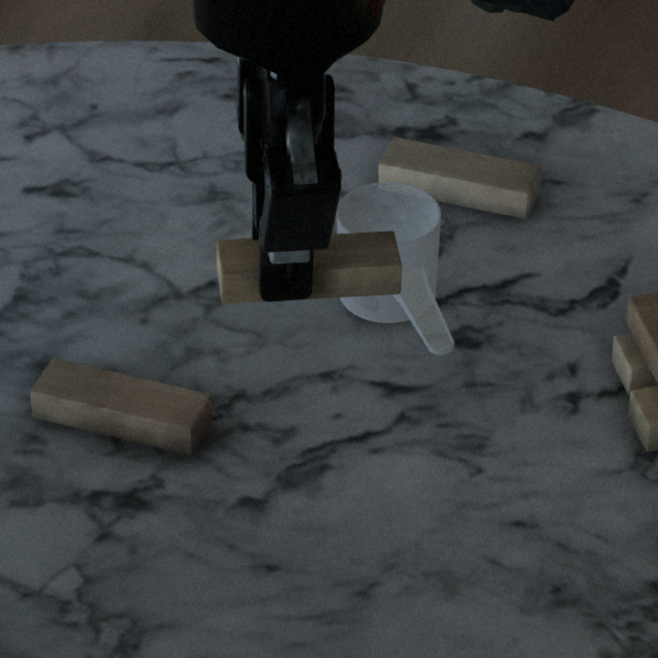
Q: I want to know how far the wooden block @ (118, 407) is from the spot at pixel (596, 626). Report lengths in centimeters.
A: ~22.9 cm
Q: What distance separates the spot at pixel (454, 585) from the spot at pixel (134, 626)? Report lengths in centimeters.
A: ~13.1 cm
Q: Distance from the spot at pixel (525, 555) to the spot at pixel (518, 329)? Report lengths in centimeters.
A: ~14.8 cm
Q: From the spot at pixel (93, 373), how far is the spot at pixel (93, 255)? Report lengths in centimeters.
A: ~10.6 cm
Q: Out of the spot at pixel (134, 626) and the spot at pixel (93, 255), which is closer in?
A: The spot at pixel (134, 626)
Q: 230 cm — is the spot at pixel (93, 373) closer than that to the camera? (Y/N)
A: Y
